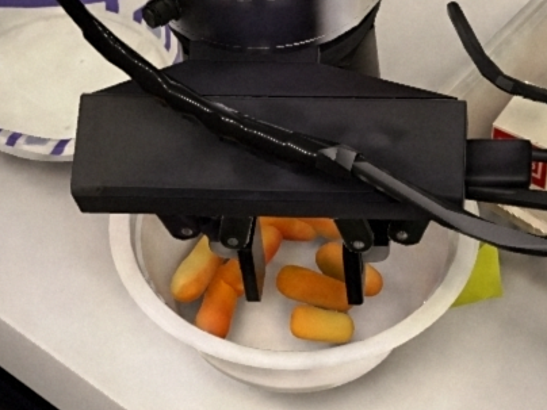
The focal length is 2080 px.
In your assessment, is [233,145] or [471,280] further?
[471,280]

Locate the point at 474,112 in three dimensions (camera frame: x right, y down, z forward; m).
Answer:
(0.094, -0.043, 0.972)

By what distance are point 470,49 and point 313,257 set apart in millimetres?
250

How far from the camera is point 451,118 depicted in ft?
2.275

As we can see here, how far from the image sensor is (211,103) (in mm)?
690

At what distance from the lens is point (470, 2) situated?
1052mm

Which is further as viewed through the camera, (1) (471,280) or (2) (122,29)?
(2) (122,29)

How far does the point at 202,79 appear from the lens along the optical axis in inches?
28.15

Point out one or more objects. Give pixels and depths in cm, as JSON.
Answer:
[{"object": "carrot", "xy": [183, 286], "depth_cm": 89.3}]

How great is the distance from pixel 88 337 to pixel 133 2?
7.80 inches

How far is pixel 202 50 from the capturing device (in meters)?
0.727

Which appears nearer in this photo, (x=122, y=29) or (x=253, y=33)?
(x=253, y=33)

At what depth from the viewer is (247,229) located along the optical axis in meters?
0.842

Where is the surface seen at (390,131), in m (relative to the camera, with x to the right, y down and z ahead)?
(0.039, -0.024, 0.694)

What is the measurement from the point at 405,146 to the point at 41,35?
38.0 centimetres

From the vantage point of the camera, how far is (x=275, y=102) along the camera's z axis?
70.2 centimetres

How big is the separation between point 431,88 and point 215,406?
21.7 centimetres

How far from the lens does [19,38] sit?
3.378 feet
